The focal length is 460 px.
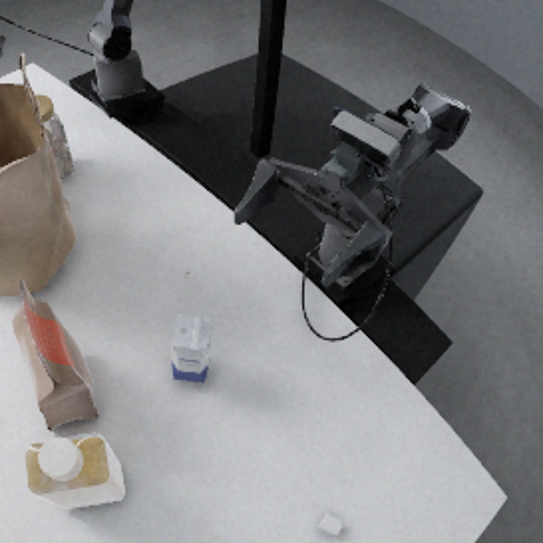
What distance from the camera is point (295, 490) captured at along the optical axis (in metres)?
0.52

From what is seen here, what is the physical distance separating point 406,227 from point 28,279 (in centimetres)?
70.4

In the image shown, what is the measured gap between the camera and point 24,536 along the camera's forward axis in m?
0.42

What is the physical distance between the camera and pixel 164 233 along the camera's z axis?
72.6cm

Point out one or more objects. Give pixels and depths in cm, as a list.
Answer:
- small paper pouch (46, 351): 43.3 cm

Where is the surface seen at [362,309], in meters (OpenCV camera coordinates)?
(0.149, 0.057, 0.733)

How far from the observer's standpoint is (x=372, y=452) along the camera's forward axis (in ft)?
1.87

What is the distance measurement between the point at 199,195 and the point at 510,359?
4.648 feet

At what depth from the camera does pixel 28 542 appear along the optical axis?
1.381 feet

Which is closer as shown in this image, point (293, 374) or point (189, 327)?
point (189, 327)

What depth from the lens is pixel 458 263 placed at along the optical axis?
1.84 metres

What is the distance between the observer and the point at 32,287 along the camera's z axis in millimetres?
616

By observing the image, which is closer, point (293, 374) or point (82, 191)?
point (293, 374)

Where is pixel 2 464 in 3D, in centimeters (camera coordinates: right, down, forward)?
(-33.3, 24.5, 46.9)

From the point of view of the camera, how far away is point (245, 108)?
1068 millimetres

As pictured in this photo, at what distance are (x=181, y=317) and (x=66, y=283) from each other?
239 mm

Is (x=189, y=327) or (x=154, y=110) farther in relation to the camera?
(x=154, y=110)

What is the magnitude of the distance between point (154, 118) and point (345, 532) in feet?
2.85
